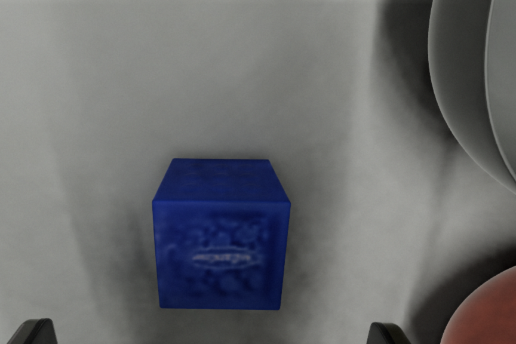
| the surface at x=33, y=293 left-right relation to gripper | left |
| the surface at x=260, y=22 side relative to gripper (left/right) | right |
| the blue cube at x=197, y=257 lateral displacement from the jaws (centimetres; use signs: + is left) | 0.7 |
| vertical fingertip jog to the surface at x=260, y=22 in wrist frame (centimetres; positive means up) | 9.2 |
| the surface at x=33, y=293 forward offset from fingertips along the gripper's axis (centimetres) | 8.7 |
| measured fingertip distance to the surface at x=72, y=285 (centimetres) | 14.4 |
